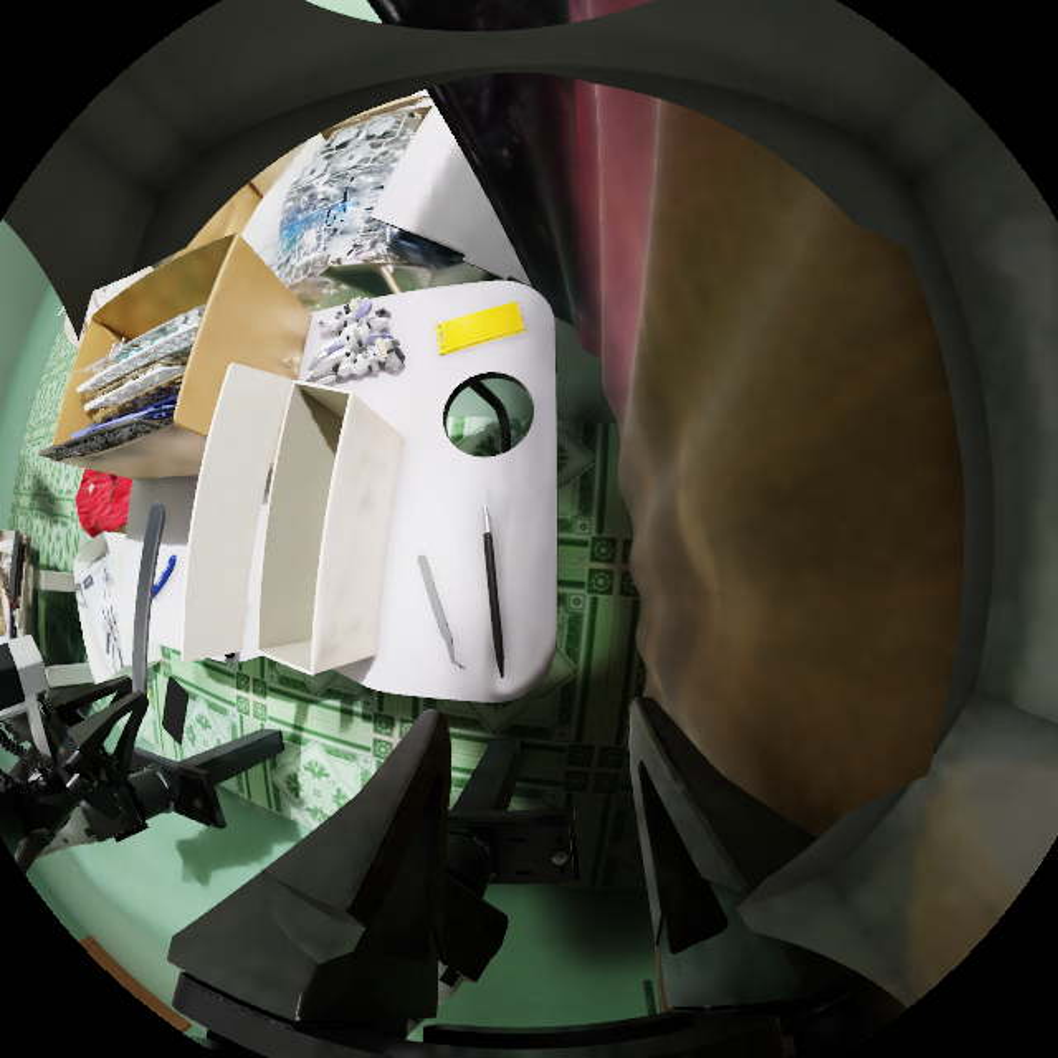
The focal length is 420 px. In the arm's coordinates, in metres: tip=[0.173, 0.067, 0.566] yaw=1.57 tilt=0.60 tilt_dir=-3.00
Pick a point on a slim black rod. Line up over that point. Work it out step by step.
Slim black rod: pixel (498, 645)
Where the gripper would land: (568, 606)
Gap right in the image ≈ -0.053 m
Gap up in the image ≈ -0.015 m
Image right, in the arm's axes = (cos(yaw), sin(yaw)) = (cos(1.57), sin(1.57)) = (0.001, 1.000)
Image up, in the arm's axes = (-sin(yaw), cos(yaw)) = (-1.000, 0.001)
Move = gap right * image right + gap up * image up = -0.053 * (0.001, 1.000) + (-0.015) * (-1.000, 0.001) = (0.015, -0.053) m
Goal = tip + move = (0.173, 0.067) + (0.015, -0.053) = (0.188, 0.014) m
Distance to move = sqrt(0.015^2 + (-0.053)^2) = 0.055 m
Lined up before moving (within 0.02 m)? 0.055 >= 0.02, so no
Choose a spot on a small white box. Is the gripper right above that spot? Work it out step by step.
Small white box: pixel (341, 544)
Where the gripper would land: (568, 606)
Gap right in the image ≈ -0.152 m
Gap up in the image ≈ 0.066 m
Image right, in the arm's axes = (cos(yaw), sin(yaw)) = (cos(1.57), sin(1.57)) = (0.001, 1.000)
Image up, in the arm's axes = (-sin(yaw), cos(yaw)) = (-1.000, 0.001)
Move = gap right * image right + gap up * image up = -0.152 * (0.001, 1.000) + 0.066 * (-1.000, 0.001) = (-0.066, -0.152) m
Goal = tip + move = (0.173, 0.067) + (-0.066, -0.152) = (0.107, -0.085) m
Distance to move = sqrt((-0.066)^2 + (-0.152)^2) = 0.166 m
Lined up (within 0.02 m)? 0.166 >= 0.02, so no
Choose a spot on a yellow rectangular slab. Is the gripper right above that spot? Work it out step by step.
Yellow rectangular slab: pixel (465, 333)
Where the gripper would land: (568, 606)
Gap right in the image ≈ -0.078 m
Gap up in the image ≈ 0.275 m
Image right, in the arm's axes = (cos(yaw), sin(yaw)) = (cos(1.57), sin(1.57)) = (0.001, 1.000)
Image up, in the arm's axes = (-sin(yaw), cos(yaw)) = (-1.000, 0.001)
Move = gap right * image right + gap up * image up = -0.078 * (0.001, 1.000) + 0.275 * (-1.000, 0.001) = (-0.275, -0.078) m
Goal = tip + move = (0.173, 0.067) + (-0.275, -0.078) = (-0.102, -0.011) m
Distance to move = sqrt((-0.275)^2 + (-0.078)^2) = 0.286 m
Lined up (within 0.02 m)? 0.286 >= 0.02, so no
